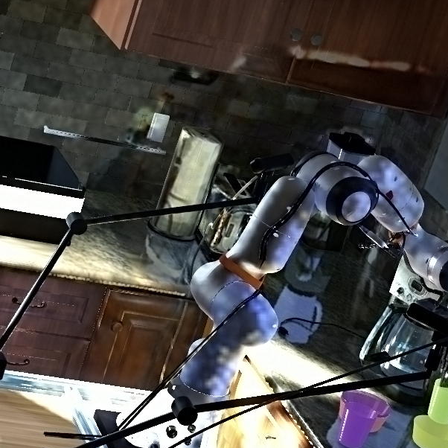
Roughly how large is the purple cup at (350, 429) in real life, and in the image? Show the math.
Real span ≈ 10.4 cm
Edges: (343, 445), (364, 404)
Span in pixels = √((364 - 343)² + (445 - 404)²) = 46 px
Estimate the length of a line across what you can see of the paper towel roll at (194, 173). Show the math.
Real span ≈ 11.8 cm
Edges: (170, 165), (211, 179)
Span in pixels = √((211 - 170)² + (179 - 165)²) = 43 px
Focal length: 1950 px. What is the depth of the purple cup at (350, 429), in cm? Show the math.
Depth = focal length × real span / span in pixels = 1950 × 10.4 / 46 = 440.9 cm
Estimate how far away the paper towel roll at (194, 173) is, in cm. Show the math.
Depth = focal length × real span / span in pixels = 1950 × 11.8 / 43 = 535.1 cm
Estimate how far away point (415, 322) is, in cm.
466.4
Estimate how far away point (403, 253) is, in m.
4.41
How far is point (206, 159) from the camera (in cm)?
518.7
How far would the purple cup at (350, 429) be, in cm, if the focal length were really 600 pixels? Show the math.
Depth = focal length × real span / span in pixels = 600 × 10.4 / 46 = 135.7 cm
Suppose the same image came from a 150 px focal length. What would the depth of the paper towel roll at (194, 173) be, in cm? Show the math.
Depth = focal length × real span / span in pixels = 150 × 11.8 / 43 = 41.2 cm
